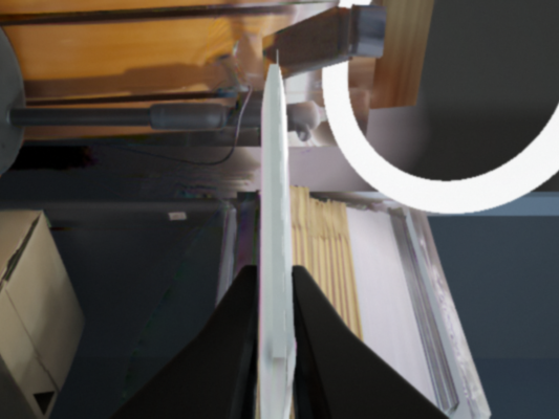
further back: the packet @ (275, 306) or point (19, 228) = point (19, 228)
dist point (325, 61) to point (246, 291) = 29.9 cm
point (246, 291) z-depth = 9.8 cm
